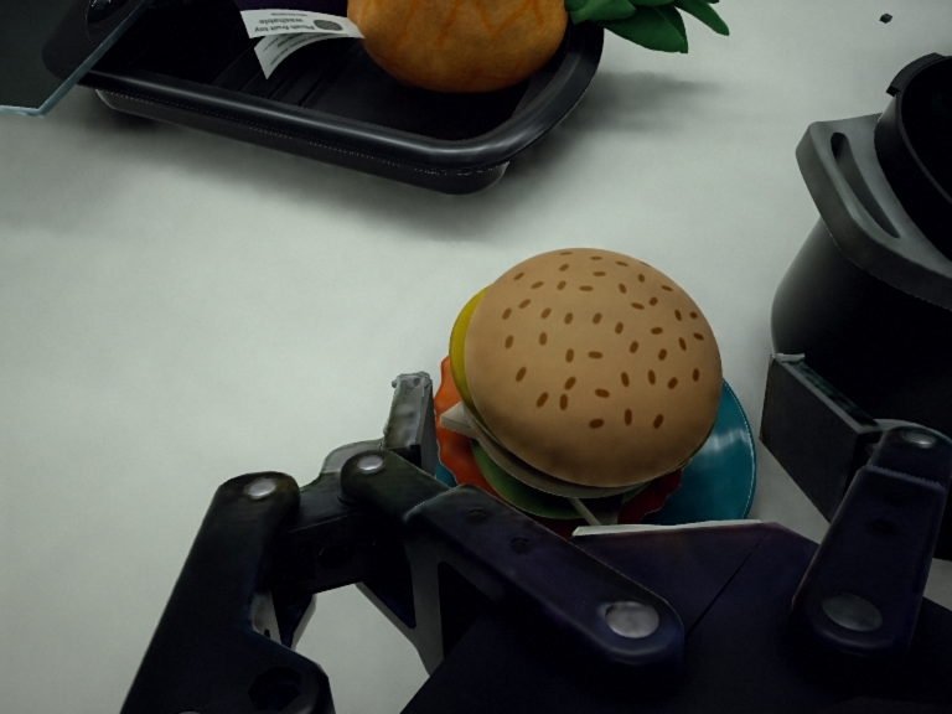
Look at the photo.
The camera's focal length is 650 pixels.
The gripper needs to line up with the spot at pixel <341, 336>; what side-to-side move does that take, in centimeters? Answer in JSON. Count right as positive. Answer: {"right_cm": -7.9}
Tell me whether the jaws would still fall short of the spot at pixel <440, 10> once pushed 20 centimeters along their axis. Answer in JSON. Answer: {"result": false}
Give the lateral move that would center the gripper on the spot at pixel <392, 371>. (in centimeters) Answer in JSON. Positive means right. Answer: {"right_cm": -6.0}
Need the vertical delta between the gripper's pointing axis and the spot at pixel <440, 10> in gripper coordinates. (in centimeters) Answer in JSON. Use signs: + is down. Answer: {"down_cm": -10.1}
Going 2 centimeters along the direction the fingers point: short of the spot at pixel <392, 371> still? Answer in JSON. Answer: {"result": true}
How far must the jaws travel forward to reach the level of the spot at pixel <341, 336>, in centimeters? Answer in JSON. Answer: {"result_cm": 6.4}
For alignment with the spot at pixel <440, 10>, what lateral step should the arm take, in centimeters? Answer in JSON. Count right as positive. Answer: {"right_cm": -4.3}
